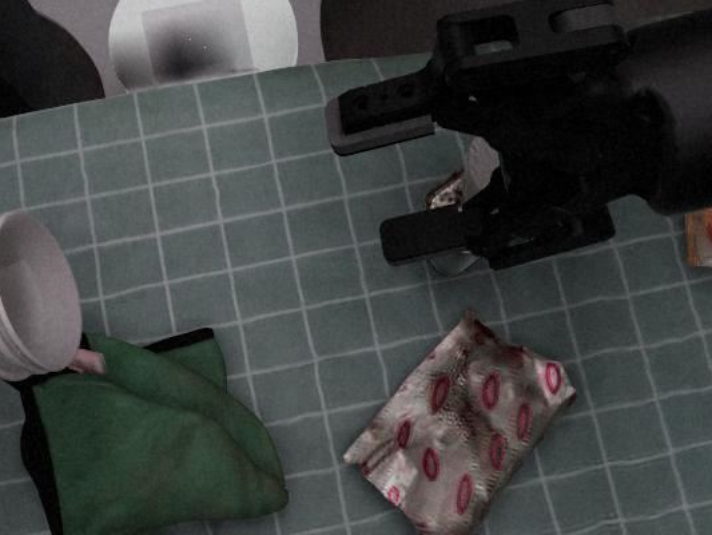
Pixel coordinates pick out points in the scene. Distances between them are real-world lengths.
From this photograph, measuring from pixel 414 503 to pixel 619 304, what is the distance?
0.697ft

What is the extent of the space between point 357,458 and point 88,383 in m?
0.186

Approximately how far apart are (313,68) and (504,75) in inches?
15.53

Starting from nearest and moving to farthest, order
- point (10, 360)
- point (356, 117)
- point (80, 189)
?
1. point (356, 117)
2. point (10, 360)
3. point (80, 189)

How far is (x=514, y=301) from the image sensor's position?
1.960ft

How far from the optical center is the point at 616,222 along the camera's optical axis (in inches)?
24.05

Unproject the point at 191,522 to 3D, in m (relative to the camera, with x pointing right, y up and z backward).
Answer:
(-0.115, -0.178, -0.563)

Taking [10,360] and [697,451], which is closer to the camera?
[10,360]

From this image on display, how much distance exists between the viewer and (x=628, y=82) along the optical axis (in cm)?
28.1

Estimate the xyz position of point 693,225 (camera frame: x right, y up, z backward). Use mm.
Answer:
(251, 31, -593)

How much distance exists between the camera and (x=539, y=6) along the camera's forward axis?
0.863 ft

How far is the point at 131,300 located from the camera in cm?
59.4

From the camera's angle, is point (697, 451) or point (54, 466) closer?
point (54, 466)

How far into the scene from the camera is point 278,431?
578mm

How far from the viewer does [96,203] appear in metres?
0.610

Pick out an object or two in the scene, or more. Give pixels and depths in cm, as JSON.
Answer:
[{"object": "paper cup", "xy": [6, 245], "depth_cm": 37.8}, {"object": "green cloth", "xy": [95, 434], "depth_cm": 50.0}]

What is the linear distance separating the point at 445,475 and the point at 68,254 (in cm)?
31.9

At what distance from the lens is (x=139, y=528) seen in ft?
1.687
